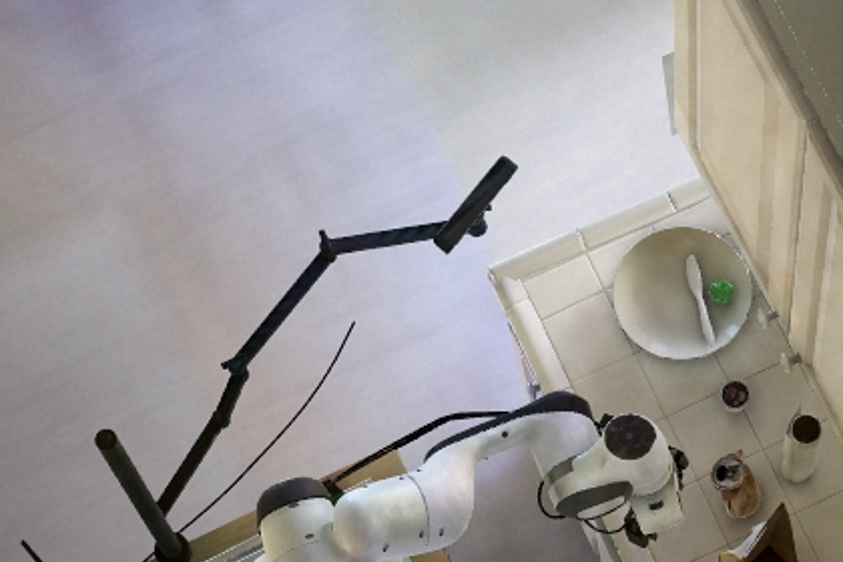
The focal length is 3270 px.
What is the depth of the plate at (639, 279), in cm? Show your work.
Actual size ≈ 21.7 cm
Edges: (612, 293), (752, 293)
Size in pixels = 752 - 612 = 140 px
Depth = focal length × actual size / size in pixels = 3270 × 21.7 / 140 = 506.9 cm
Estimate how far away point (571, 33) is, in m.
6.229
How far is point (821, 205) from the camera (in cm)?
385.1
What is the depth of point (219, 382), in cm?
603.9
